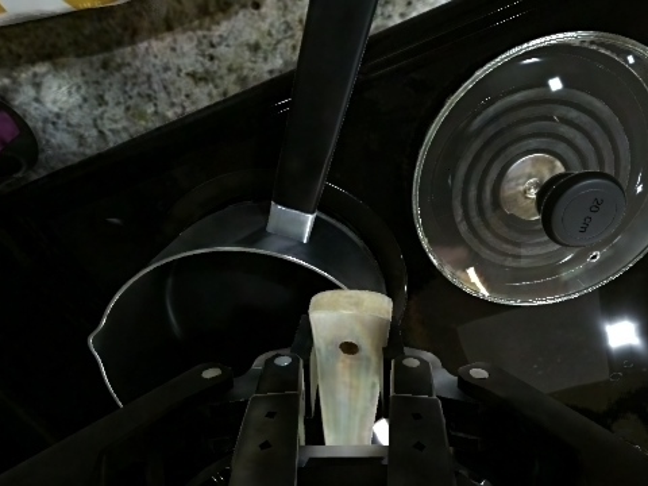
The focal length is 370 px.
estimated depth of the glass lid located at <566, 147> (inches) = 9
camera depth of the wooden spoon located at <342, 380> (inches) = 6
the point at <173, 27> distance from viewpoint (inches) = 13
